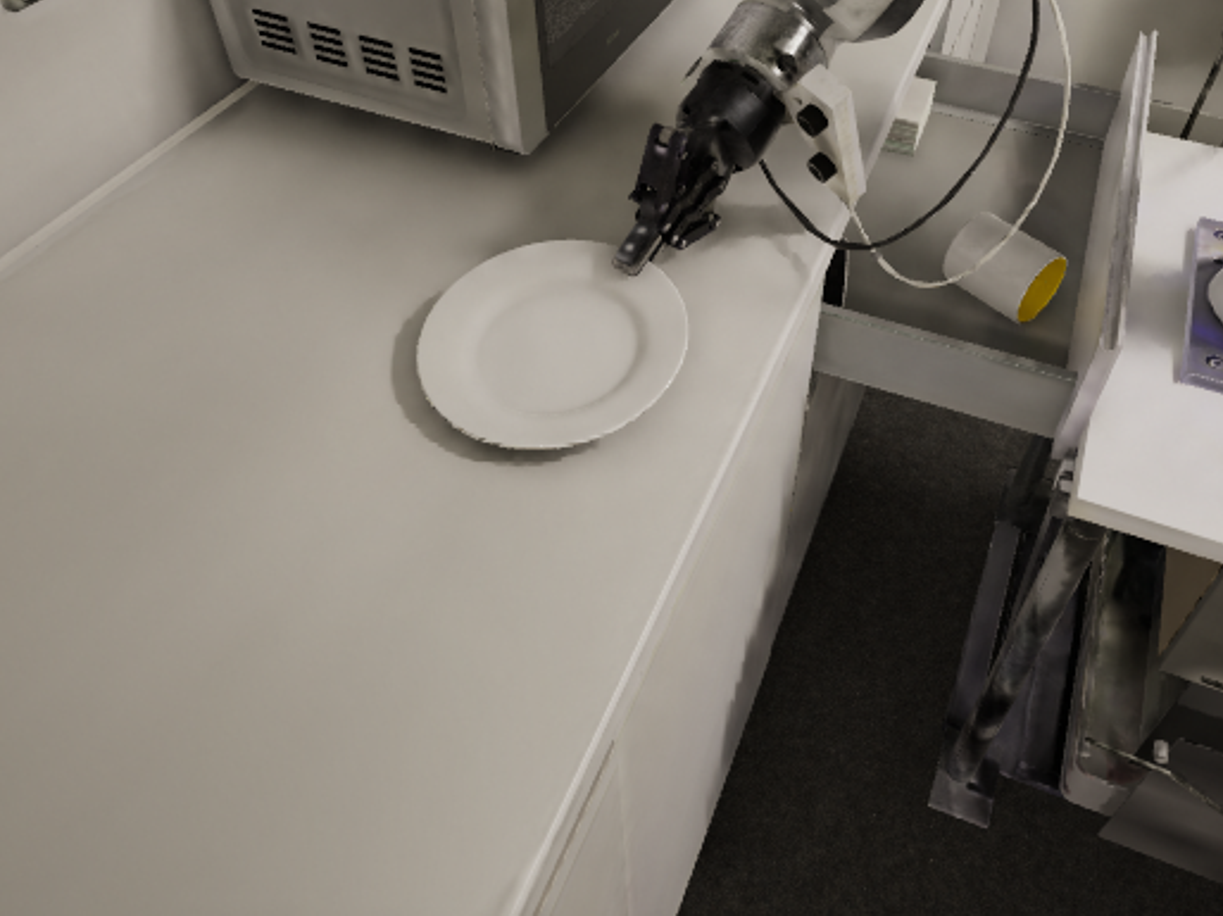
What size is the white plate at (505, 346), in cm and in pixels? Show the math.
Actual size ≈ 18.8 cm
Edges: (416, 344), (687, 344)
Size in pixels = 687 - 416 = 271 px
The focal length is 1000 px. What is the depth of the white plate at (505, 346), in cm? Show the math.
Depth = focal length * actual size / size in pixels = 1000 * 18.8 / 271 = 69.4 cm
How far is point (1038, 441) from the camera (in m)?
1.514
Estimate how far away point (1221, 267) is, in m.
1.026
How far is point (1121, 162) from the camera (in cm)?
104.3
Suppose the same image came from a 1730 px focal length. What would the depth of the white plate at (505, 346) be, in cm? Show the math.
Depth = focal length * actual size / size in pixels = 1730 * 18.8 / 271 = 120.0 cm
